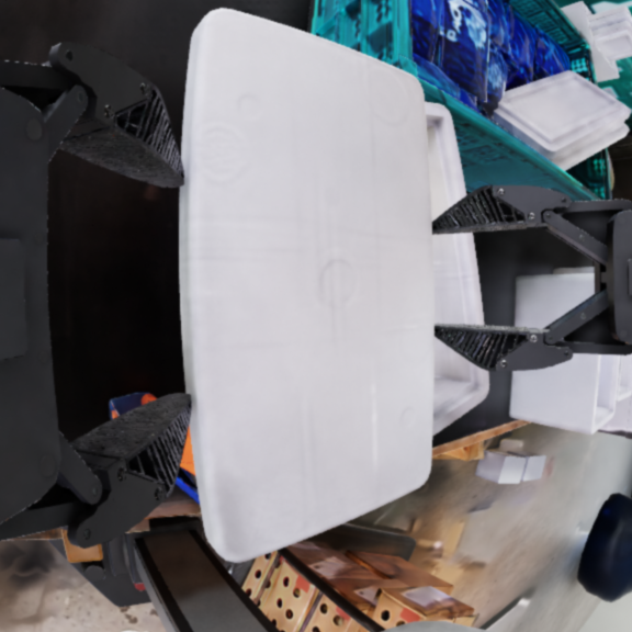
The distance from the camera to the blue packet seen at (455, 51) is 44.5 cm.
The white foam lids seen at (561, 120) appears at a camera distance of 55.6 cm.
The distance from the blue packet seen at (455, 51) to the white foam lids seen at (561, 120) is 24.9 cm.
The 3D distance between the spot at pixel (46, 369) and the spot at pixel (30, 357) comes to 0.5 cm.
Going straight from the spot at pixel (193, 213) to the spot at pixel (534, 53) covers 82.1 cm.
